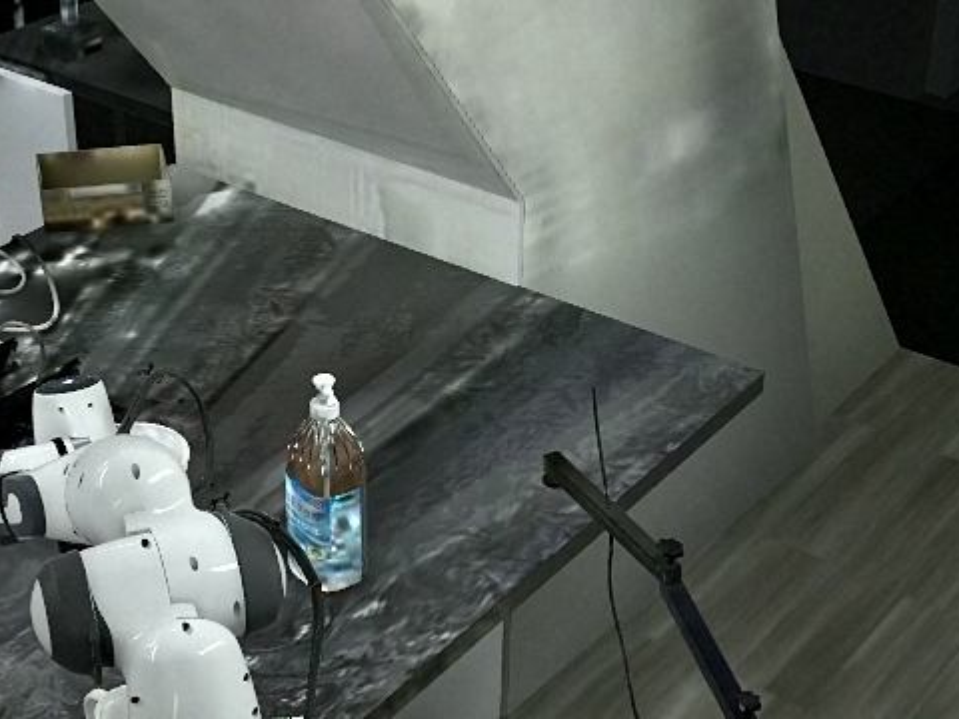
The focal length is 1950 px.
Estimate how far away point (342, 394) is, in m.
3.063
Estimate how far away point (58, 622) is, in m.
1.639
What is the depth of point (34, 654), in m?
2.488
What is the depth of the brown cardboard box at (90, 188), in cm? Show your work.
True size ≈ 23.0 cm
Edges: (40, 193), (171, 182)
Size in the image = sqrt((171 - 40)^2 + (193 - 182)^2) = 131 px
Depth = focal length * true size / size in the image = 1950 * 23.0 / 131 = 342.4 cm
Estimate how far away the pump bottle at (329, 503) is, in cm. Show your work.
True size ≈ 10.8 cm
Edges: (286, 503), (365, 503)
Size in the image = 365 - 286 = 79 px
Depth = focal length * true size / size in the image = 1950 * 10.8 / 79 = 266.6 cm
